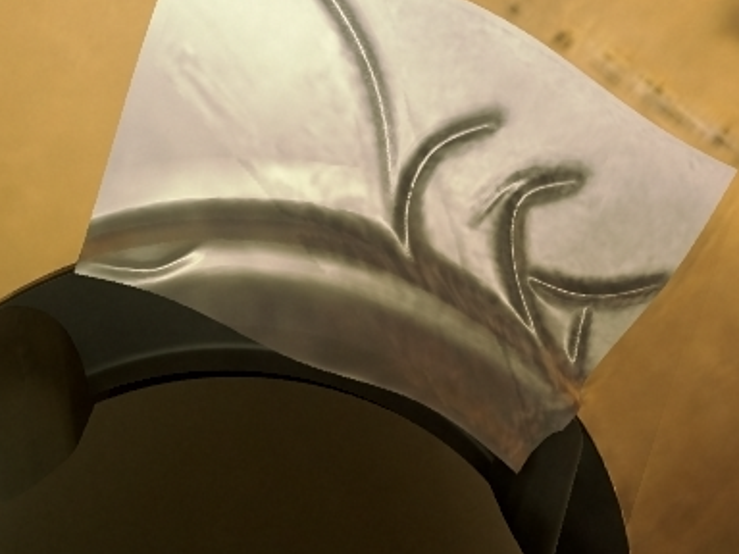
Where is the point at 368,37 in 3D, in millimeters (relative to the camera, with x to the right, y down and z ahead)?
(0, -27, 120)

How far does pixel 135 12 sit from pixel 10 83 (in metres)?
0.02

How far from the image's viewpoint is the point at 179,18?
11.7cm

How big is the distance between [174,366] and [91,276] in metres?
0.01

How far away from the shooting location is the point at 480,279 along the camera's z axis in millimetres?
129

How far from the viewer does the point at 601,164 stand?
0.13 m

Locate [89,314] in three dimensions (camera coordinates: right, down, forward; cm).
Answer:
(-3.3, 0.4, 12.3)

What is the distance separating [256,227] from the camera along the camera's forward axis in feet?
0.40

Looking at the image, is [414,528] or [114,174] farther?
[114,174]

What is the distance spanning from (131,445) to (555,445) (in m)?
0.05

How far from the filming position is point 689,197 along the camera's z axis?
0.423 ft

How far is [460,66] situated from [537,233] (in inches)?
0.87

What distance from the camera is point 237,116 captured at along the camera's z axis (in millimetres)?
121

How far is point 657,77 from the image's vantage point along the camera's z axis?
0.409ft

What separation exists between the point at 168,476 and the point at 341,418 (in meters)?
0.02

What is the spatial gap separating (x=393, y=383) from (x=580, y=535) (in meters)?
0.04

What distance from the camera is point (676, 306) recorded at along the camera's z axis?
0.437 ft

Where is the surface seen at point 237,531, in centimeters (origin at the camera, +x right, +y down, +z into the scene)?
(-1.1, 2.1, 8.8)

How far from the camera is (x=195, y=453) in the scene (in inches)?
3.99
